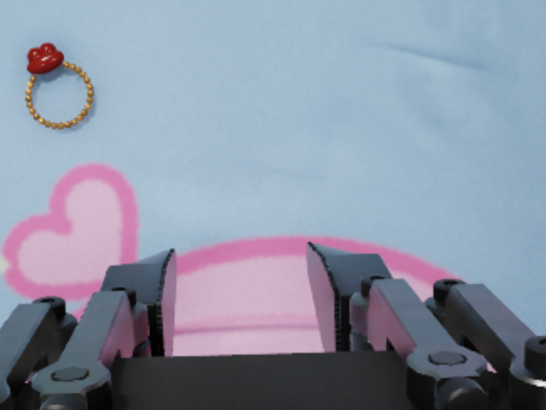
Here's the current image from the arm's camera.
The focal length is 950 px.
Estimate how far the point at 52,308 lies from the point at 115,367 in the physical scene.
2.6 cm

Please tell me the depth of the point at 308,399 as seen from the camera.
13.6 cm

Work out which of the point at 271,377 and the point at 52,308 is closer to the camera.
The point at 271,377

